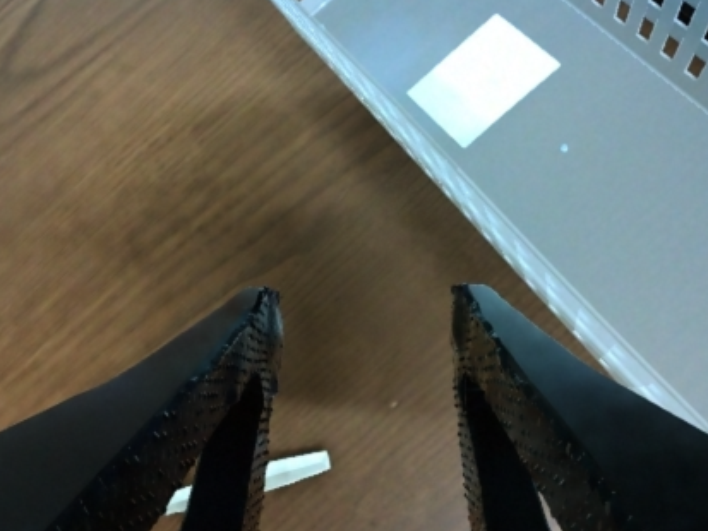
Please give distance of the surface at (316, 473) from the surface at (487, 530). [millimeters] 174mm
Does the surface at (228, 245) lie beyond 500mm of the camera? no
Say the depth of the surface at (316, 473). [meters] 0.23m
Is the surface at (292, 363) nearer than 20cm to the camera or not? no
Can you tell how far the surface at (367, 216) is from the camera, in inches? 10in
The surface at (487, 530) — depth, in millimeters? 71mm
